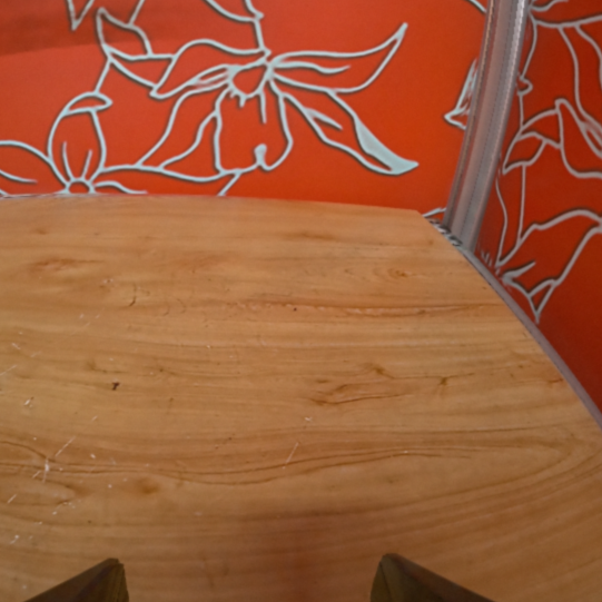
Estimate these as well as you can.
> Where along the depth axis is pixel (49, 33), counting from the camera?
0.319 m
> Estimate depth: pixel (486, 335).
0.282 m
> How far are pixel (486, 335) and pixel (142, 207) from each other?
0.330 m
> Which is the far one, pixel (353, 294) or pixel (392, 30)?
pixel (392, 30)
> camera to pixel (142, 207) distance pls
0.390 m
> please estimate depth for pixel (397, 72)
0.409 m
> is pixel (374, 530) closer than 0.25 m to the camera
yep
> Could you tell me how far apart pixel (353, 294) and pixel (374, 530) really are?
0.179 m
